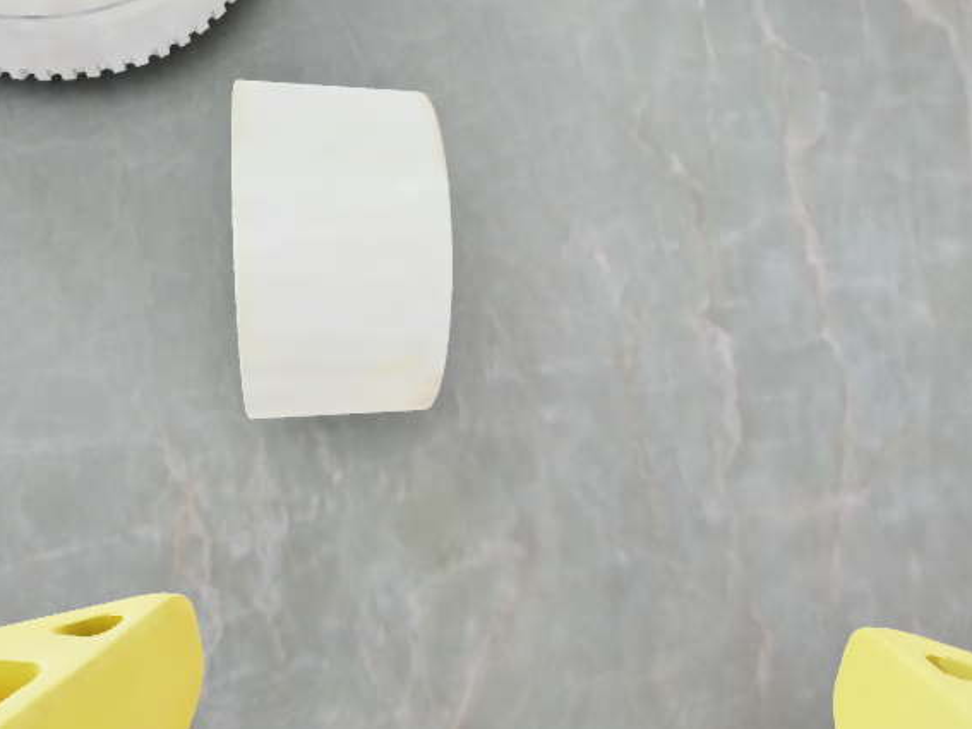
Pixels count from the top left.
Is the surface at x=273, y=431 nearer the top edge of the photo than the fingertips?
yes

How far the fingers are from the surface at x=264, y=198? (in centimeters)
7.8

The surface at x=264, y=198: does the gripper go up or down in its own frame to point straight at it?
up

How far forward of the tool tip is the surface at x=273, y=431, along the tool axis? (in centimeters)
8.6

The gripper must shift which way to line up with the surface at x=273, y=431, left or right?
left

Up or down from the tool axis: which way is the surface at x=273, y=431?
down

